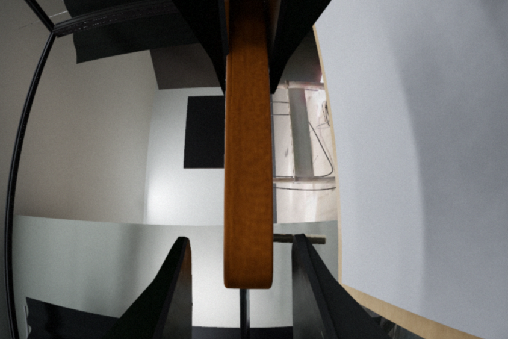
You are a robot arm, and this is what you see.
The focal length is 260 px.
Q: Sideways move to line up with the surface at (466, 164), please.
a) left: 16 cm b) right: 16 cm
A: b) right: 16 cm
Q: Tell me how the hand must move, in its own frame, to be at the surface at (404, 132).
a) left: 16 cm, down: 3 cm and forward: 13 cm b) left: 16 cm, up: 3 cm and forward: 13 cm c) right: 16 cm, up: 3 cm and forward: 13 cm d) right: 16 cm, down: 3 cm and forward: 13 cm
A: c) right: 16 cm, up: 3 cm and forward: 13 cm
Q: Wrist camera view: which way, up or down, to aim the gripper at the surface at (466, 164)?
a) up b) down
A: a) up
